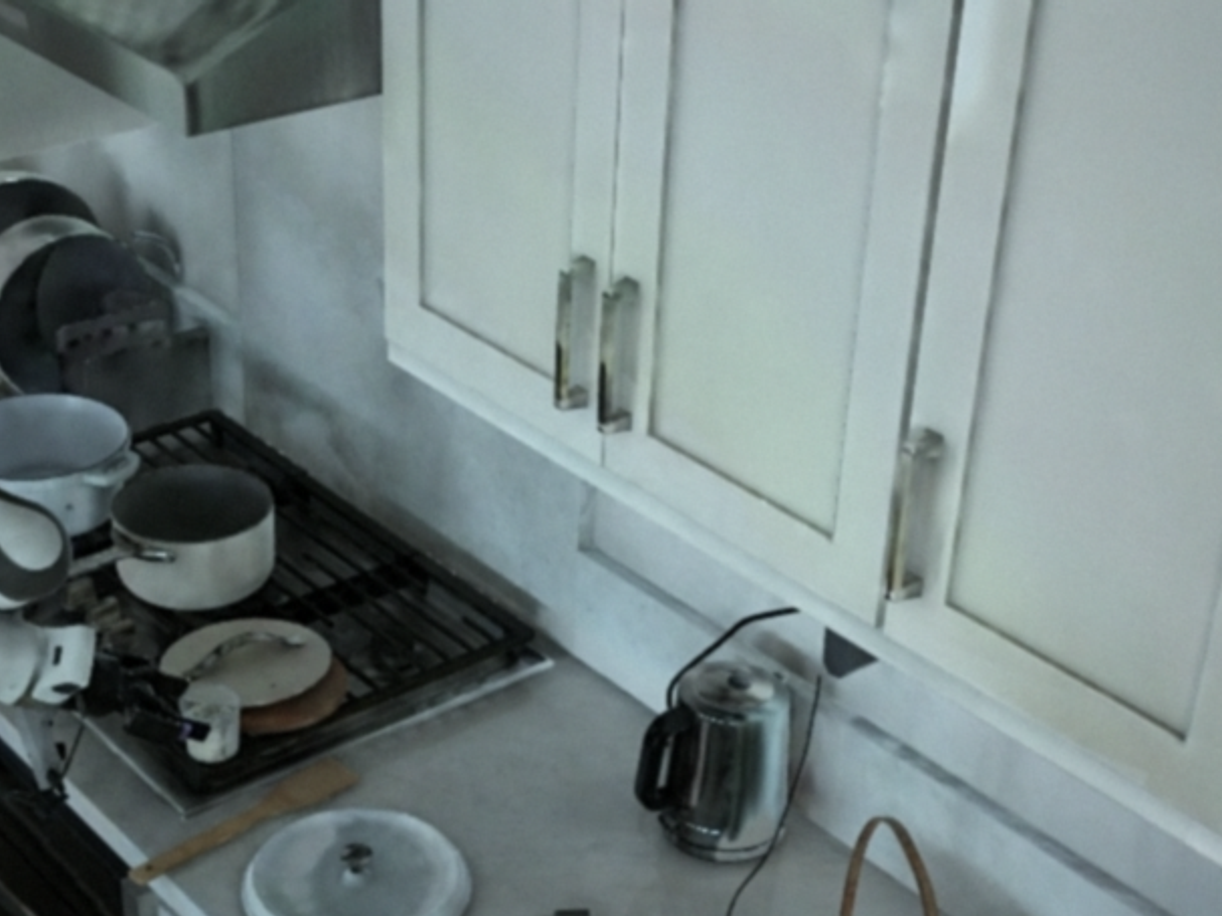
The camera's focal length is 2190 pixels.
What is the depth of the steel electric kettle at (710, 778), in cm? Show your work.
Actual span: about 20.4 cm
Edge pixels: (708, 849), (714, 662)
Span in pixels = sqrt((714 - 708)^2 + (849 - 662)^2) = 187 px
Distance = focal length * actual span / span in pixels = 2190 * 20.4 / 187 = 238.9 cm
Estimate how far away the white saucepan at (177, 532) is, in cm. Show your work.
Actual span: about 20.5 cm
Edge pixels: (111, 515), (273, 557)
Span in pixels = sqrt((273 - 111)^2 + (557 - 515)^2) = 167 px
Distance = focal length * actual span / span in pixels = 2190 * 20.5 / 167 = 268.8 cm
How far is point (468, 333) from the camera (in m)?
2.166
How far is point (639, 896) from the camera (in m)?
2.346
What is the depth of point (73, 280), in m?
3.300
